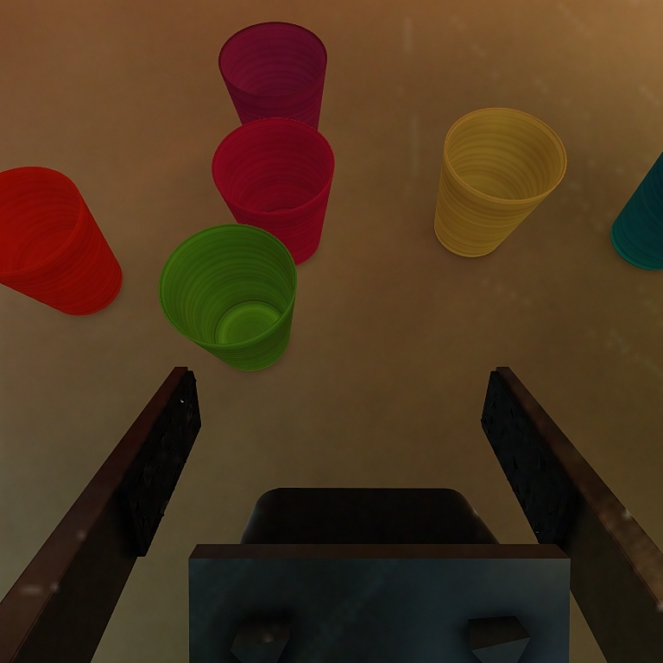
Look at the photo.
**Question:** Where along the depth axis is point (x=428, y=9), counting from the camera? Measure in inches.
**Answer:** Approx. 17.8 inches.

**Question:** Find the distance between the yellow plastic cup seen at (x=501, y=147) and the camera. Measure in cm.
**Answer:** Approx. 31.2 centimetres.

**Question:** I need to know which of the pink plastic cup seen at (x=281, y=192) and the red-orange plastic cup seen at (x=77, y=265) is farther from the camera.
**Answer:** The pink plastic cup.

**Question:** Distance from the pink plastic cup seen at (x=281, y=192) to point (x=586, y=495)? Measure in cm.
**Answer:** Approx. 29.8 centimetres.

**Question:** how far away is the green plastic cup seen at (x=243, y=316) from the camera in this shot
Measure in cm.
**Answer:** Approx. 32.1 centimetres.

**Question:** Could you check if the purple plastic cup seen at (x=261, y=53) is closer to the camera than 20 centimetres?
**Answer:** No.

